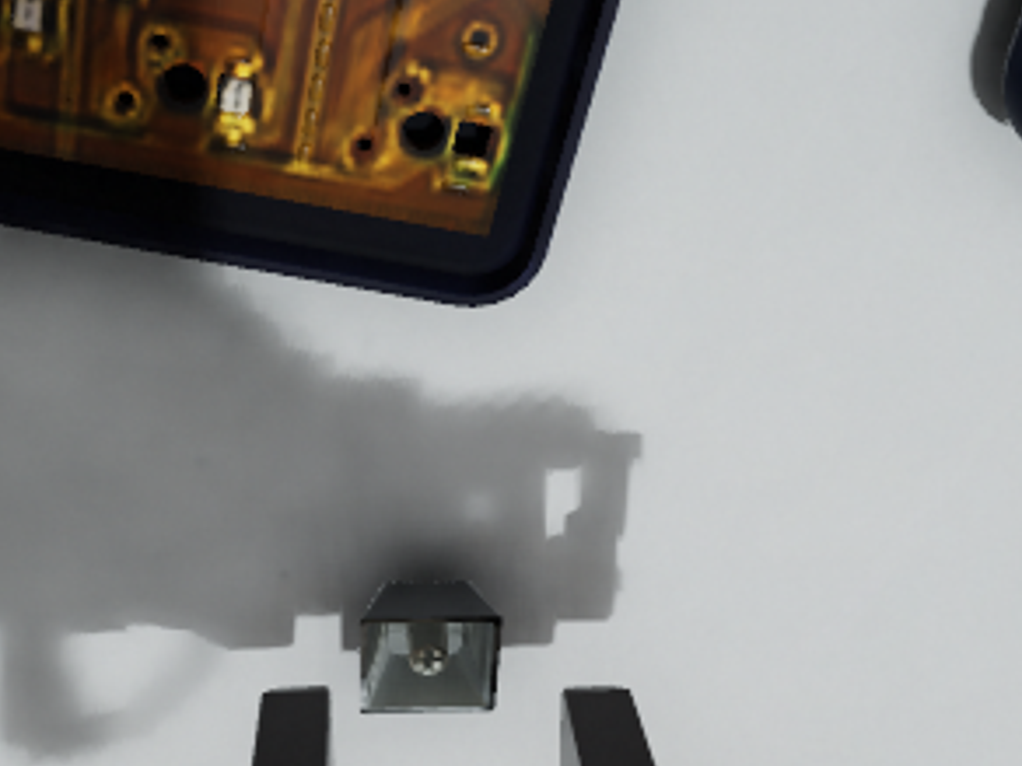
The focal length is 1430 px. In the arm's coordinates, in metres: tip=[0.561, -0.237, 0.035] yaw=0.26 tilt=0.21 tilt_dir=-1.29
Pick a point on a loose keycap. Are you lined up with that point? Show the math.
Loose keycap: pixel (460, 627)
Spot straight below the gripper: (437, 618)
Offset right in the picture ≈ 0.004 m
Offset up in the picture ≈ -0.002 m
Picture right, in the arm's axes = (cos(yaw), sin(yaw)) = (cos(0.26), sin(0.26)) = (0.966, 0.257)
Picture up, in the arm's axes = (-sin(yaw), cos(yaw)) = (-0.257, 0.966)
Move = offset right × picture right + offset up × picture up = 0.004 × (0.966, 0.257) + (-0.002) × (-0.257, 0.966) = (0.004, -0.001) m
Goal = tip + move = (0.561, -0.237) + (0.004, -0.001) = (0.565, -0.238) m
Length of the move = √(0.004² + (-0.001)²) = 0.004 m
Lined up (within 0.02 m)? 0.004 < 0.02, so yes
